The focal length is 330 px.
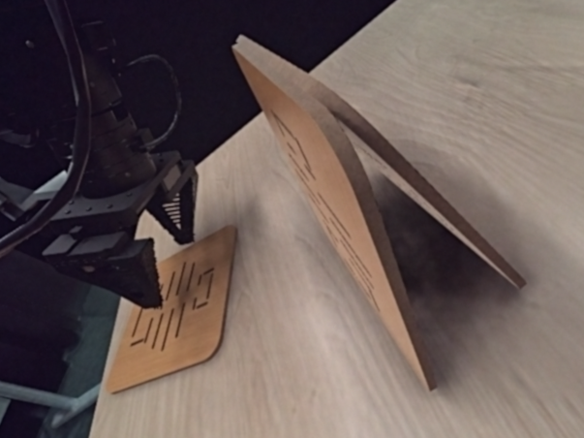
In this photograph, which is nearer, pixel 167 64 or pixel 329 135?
pixel 329 135

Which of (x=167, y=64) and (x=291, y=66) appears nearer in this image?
(x=291, y=66)

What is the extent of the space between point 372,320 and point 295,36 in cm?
127.2

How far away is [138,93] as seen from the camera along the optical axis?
4.175 feet

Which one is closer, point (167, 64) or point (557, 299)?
point (557, 299)

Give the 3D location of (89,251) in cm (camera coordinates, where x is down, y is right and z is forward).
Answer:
(2.3, -13.5, 23.2)

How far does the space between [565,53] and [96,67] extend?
30.9 centimetres

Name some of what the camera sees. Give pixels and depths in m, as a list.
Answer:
- orange brown wooden slotted board (354, 131): 0.079 m

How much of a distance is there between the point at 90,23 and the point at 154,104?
3.925 feet

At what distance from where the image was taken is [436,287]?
0.177 metres

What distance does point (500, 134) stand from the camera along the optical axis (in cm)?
21.2

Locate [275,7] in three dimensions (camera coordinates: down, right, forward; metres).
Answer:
(-0.715, -0.048, 1.179)

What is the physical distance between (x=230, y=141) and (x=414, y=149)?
1.009 feet

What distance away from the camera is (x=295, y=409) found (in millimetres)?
184

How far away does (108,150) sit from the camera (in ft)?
0.785

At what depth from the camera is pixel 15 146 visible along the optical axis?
135.8 centimetres

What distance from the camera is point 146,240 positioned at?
244mm

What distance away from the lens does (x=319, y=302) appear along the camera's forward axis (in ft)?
0.720
